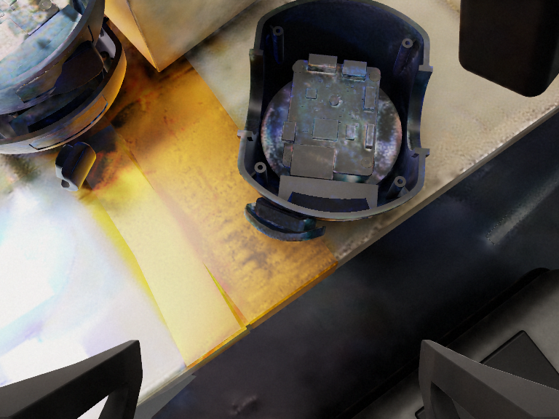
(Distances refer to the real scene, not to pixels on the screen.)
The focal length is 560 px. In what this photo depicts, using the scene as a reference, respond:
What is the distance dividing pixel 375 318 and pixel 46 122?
83.2 cm

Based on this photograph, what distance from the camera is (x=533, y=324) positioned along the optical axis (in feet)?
2.629

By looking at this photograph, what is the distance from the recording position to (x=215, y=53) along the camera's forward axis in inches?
11.56

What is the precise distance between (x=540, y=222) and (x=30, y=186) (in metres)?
0.977

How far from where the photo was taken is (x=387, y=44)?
264 mm

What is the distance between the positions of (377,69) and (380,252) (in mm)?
799

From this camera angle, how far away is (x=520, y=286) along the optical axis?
2.984 ft

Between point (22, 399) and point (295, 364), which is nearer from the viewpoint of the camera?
point (22, 399)

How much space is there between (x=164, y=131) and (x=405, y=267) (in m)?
0.804

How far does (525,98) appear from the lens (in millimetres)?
283

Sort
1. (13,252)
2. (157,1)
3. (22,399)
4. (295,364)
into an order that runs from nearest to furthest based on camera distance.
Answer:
1. (22,399)
2. (157,1)
3. (13,252)
4. (295,364)

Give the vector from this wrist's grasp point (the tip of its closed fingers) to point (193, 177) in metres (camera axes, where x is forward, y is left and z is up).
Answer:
(0.095, 0.042, 0.063)

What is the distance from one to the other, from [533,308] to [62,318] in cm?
73.2

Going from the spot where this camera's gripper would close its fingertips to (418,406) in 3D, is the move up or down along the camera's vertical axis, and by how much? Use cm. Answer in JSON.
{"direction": "down", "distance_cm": 22.5}

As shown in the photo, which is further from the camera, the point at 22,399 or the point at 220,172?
the point at 220,172

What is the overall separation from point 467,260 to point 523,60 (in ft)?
3.128

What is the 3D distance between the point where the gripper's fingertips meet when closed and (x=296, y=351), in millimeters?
826

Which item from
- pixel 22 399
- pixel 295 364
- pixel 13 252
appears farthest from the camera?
pixel 295 364

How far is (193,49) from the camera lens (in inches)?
11.59

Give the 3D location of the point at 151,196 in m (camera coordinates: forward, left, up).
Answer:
(0.271, 0.061, 0.006)

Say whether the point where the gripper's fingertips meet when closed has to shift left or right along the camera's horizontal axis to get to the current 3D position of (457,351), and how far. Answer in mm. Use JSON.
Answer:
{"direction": "right", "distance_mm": 256}

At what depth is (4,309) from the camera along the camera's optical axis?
257 millimetres

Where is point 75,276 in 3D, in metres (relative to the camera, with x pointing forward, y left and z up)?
(0.261, 0.094, -0.031)

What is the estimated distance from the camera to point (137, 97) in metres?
0.287

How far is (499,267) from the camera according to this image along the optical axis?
3.333 ft

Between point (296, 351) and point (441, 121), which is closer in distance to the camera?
point (441, 121)

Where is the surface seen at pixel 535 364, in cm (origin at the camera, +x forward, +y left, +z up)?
(77.9, -35.8, -21.7)
